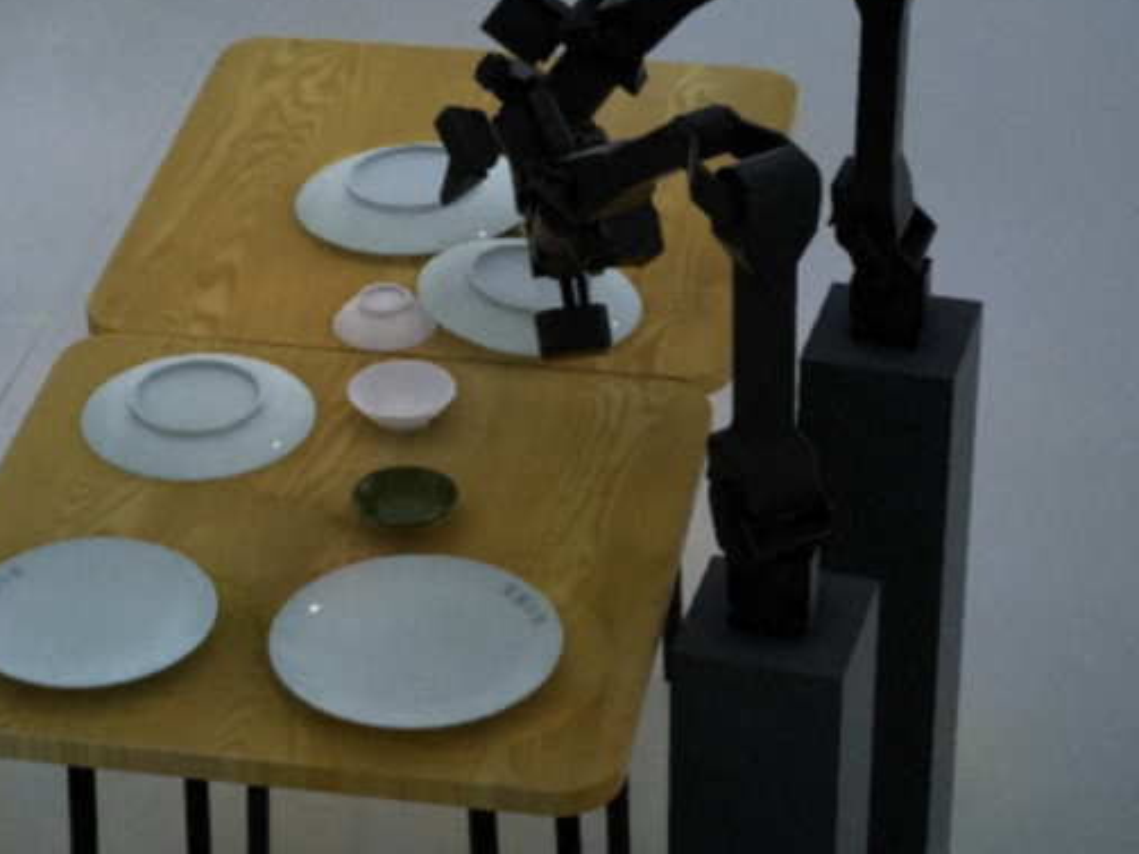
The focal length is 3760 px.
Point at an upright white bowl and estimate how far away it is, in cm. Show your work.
Position in the image: (433, 388)
Endpoints: (349, 395), (454, 395)
Size in the image = 454 - 349 = 105 px
Physical size ≈ 9.2 cm
Depth = focal length · physical size / size in the image = 3760 · 9.2 / 105 = 329.4 cm
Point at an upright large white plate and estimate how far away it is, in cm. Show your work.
Position in the image: (352, 642)
Endpoints: (269, 642), (561, 642)
Size in the image = 561 - 269 = 292 px
Physical size ≈ 23.1 cm
Depth = focal length · physical size / size in the image = 3760 · 23.1 / 292 = 297.5 cm
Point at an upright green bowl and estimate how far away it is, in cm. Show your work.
Position in the image: (420, 497)
Endpoints: (350, 500), (457, 500)
Size in the image = 457 - 350 = 107 px
Physical size ≈ 8.9 cm
Depth = focal length · physical size / size in the image = 3760 · 8.9 / 107 = 312.7 cm
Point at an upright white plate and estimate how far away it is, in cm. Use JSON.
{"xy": [123, 615], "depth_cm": 303.4}
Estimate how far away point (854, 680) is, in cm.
301.4
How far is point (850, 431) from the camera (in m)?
3.38
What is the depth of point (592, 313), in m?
3.20
